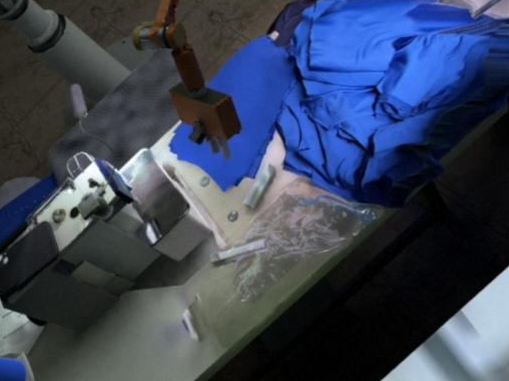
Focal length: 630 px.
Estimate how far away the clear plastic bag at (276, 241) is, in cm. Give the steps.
Actual span: about 27.6 cm
Edges: (232, 278), (335, 192)
Span in the image = sqrt((335 - 232)^2 + (278 - 192)^2) = 134 px
Distance = focal length * actual span / span in the image = 630 * 27.6 / 134 = 129.8 cm
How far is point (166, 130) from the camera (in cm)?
184.7
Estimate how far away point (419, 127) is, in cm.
116.7
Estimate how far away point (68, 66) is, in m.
2.093
